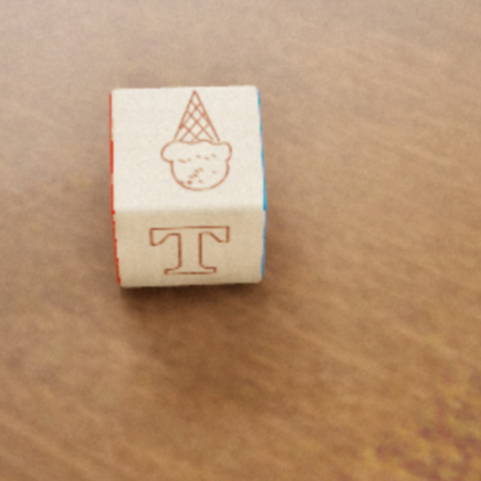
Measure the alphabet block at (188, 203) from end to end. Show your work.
Physical size ≈ 4.1 cm
Edge pixels: (185, 86), (191, 284)
Apparent size = √((191 − 185)² + (284 − 86)²) = 198 px
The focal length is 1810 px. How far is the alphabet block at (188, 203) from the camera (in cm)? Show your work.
Distance = focal length × physical size / apparent size = 1810 × 4.1 / 198 = 37.5 cm
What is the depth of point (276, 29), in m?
0.412
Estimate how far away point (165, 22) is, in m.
0.411
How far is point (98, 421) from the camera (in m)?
0.359
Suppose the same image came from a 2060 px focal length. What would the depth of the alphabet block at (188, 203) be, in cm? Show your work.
Distance = focal length × physical size / apparent size = 2060 × 4.1 / 198 = 42.7 cm
